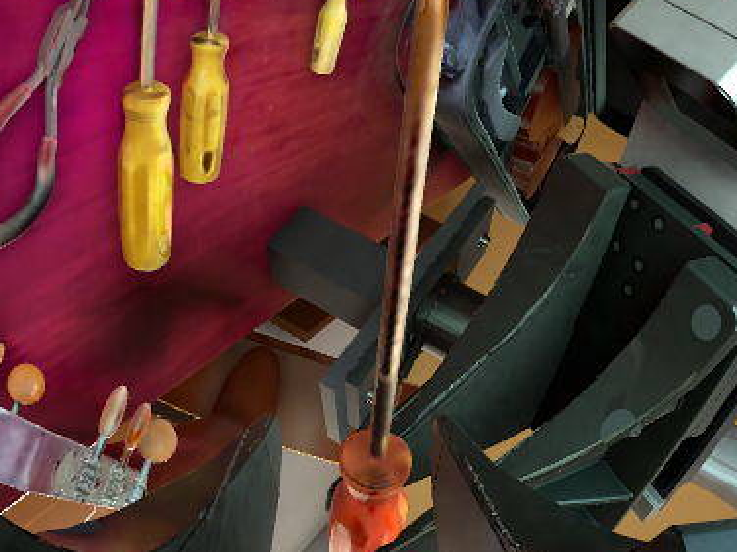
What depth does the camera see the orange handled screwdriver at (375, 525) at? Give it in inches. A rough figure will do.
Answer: I'd say 7 inches.
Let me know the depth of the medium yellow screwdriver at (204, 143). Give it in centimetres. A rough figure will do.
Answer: The depth is 39 centimetres.
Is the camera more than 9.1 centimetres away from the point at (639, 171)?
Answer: Yes
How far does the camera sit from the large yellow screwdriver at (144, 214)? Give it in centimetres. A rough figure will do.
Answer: 37 centimetres.
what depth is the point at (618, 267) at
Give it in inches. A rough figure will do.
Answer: Approximately 7 inches.
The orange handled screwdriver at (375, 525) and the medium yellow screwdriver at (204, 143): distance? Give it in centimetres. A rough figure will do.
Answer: Close to 28 centimetres.
